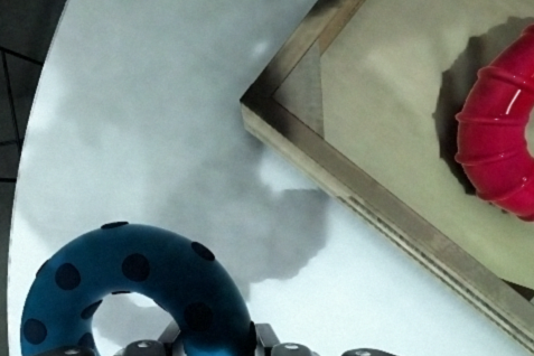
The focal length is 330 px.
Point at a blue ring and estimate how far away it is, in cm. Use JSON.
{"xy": [226, 326], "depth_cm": 11.3}
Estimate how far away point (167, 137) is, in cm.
19.2
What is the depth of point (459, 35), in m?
0.171
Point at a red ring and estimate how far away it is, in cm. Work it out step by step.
Location: (490, 151)
Edge pixels: (518, 38), (518, 218)
Span in the image = 218 − 38 = 180 px
Real span ≈ 8.0 cm
Distance from the camera = focal length × real span / span in the image = 330 × 8.0 / 180 = 14.7 cm
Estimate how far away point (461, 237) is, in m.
0.176
